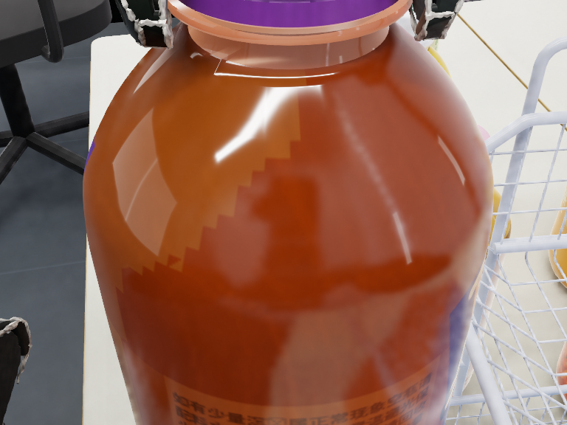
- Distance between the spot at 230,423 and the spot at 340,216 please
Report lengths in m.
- 0.036 meters
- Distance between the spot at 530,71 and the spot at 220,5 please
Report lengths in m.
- 0.647 meters
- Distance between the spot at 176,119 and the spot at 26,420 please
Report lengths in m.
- 1.295 meters
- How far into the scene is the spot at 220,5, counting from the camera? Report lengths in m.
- 0.073 meters
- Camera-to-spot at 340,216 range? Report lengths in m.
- 0.076 meters
